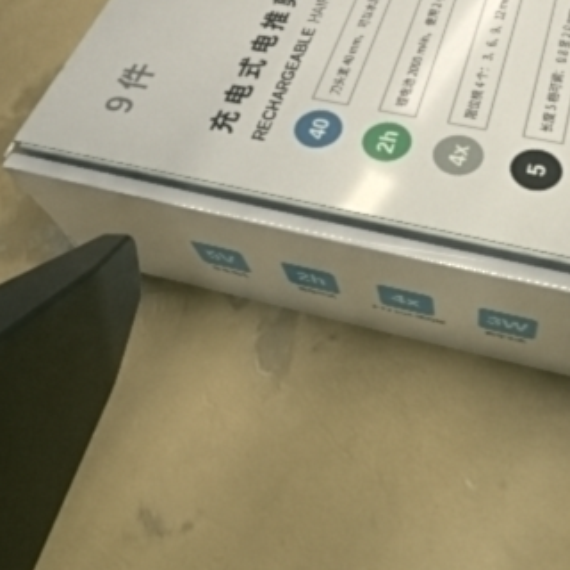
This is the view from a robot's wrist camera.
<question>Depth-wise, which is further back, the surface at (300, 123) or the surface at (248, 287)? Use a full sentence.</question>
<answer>Of the surface at (300, 123) and the surface at (248, 287), the more remote from the camera is the surface at (248, 287).</answer>
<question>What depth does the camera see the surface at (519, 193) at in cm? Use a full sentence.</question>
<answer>The camera's distance to the surface at (519, 193) comes out to 19.4 centimetres.</answer>
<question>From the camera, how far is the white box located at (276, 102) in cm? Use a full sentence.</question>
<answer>The white box located at (276, 102) has a depth from the camera of 22.2 centimetres.</answer>
